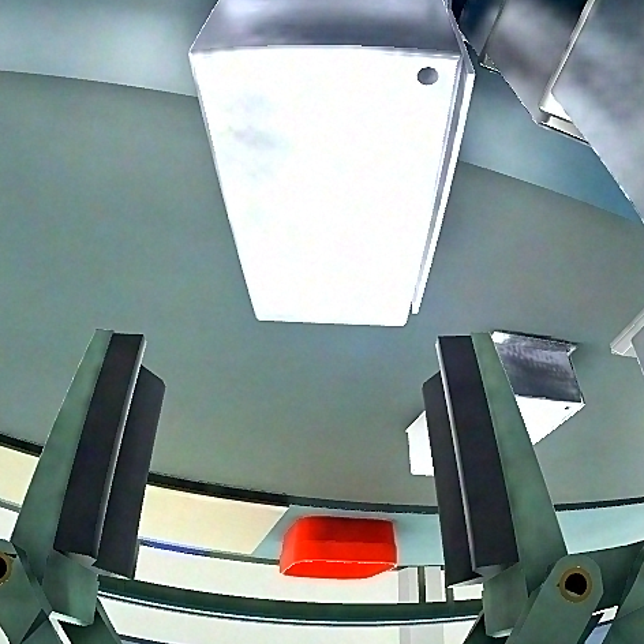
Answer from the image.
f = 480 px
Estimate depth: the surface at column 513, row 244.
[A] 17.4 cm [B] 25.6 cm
[A] 17.4 cm
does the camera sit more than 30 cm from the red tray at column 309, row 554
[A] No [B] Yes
[B] Yes
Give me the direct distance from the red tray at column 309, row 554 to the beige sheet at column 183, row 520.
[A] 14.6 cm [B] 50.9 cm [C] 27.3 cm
[A] 14.6 cm
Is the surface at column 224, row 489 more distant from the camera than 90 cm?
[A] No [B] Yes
[A] No
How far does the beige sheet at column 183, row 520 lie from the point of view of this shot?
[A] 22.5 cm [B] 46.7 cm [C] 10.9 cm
[B] 46.7 cm
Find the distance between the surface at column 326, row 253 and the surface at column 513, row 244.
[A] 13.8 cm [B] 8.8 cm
[B] 8.8 cm
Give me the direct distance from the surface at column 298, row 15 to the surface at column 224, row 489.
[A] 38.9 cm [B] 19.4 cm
[A] 38.9 cm
